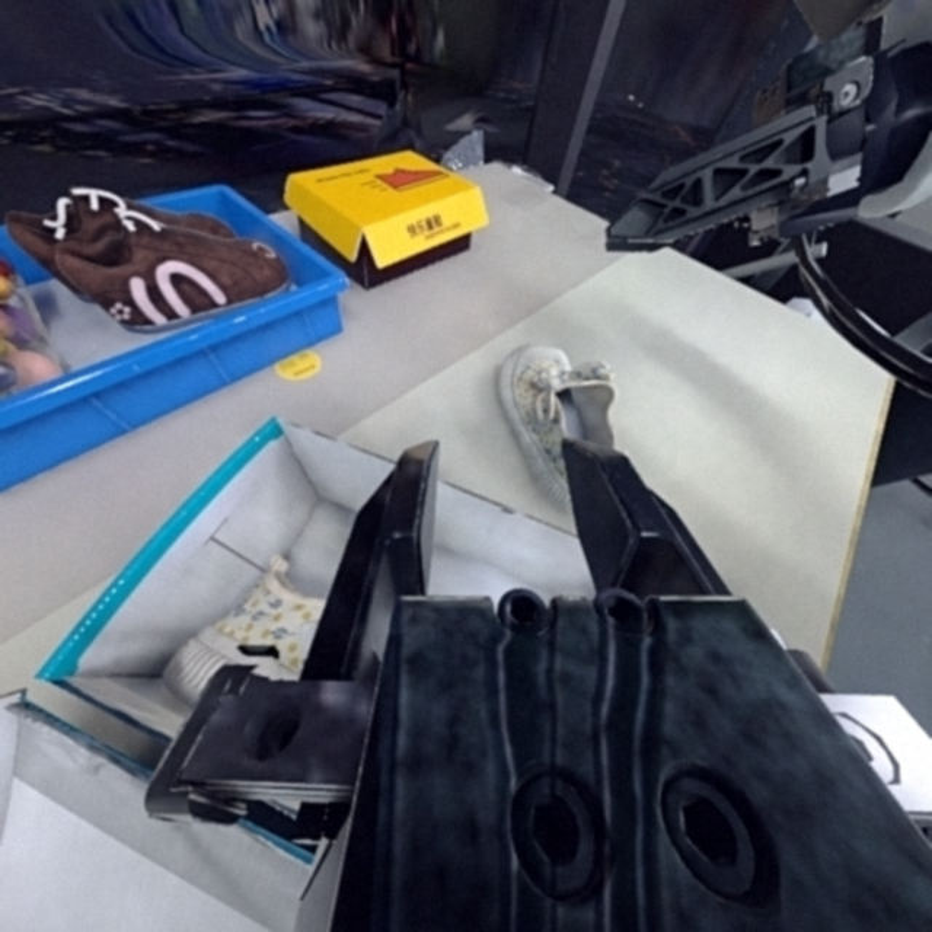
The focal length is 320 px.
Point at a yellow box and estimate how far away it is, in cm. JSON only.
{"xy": [385, 226], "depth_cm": 36.8}
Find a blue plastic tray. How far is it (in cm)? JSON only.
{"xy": [150, 388], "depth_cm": 26.4}
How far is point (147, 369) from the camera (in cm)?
24.4
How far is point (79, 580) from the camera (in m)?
0.215
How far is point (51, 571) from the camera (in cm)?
21.6
